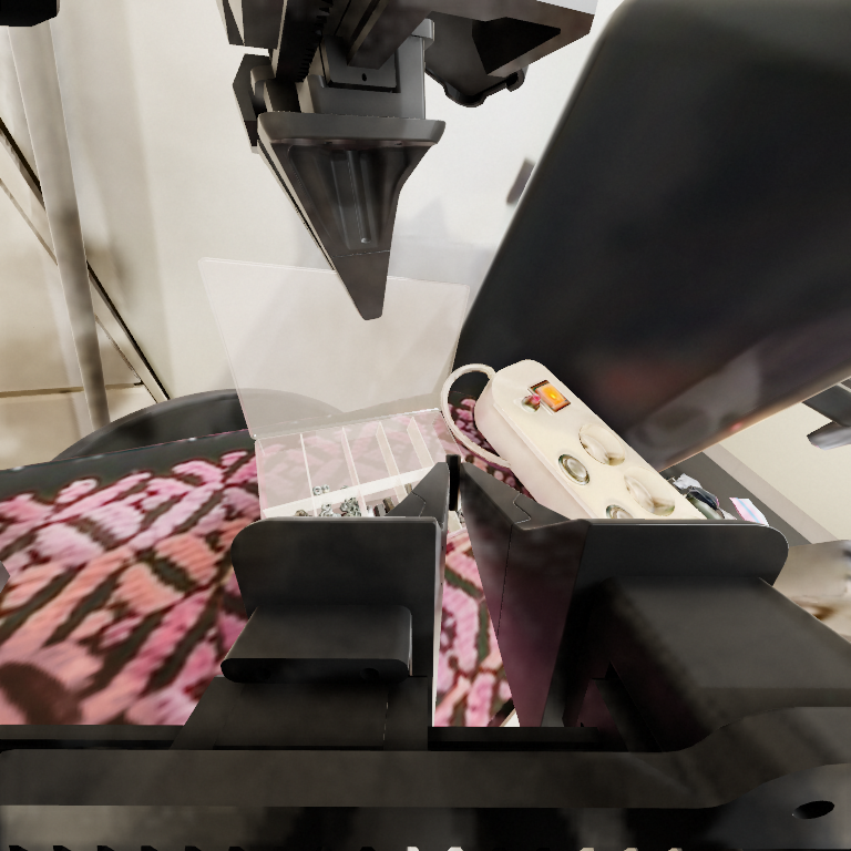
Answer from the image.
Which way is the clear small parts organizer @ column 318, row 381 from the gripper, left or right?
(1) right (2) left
(2)

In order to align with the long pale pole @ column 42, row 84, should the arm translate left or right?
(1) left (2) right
(1)

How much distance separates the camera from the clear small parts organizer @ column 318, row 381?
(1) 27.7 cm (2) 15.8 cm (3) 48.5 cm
(2)

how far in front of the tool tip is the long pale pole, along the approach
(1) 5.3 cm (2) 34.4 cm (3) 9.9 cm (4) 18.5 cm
(4)

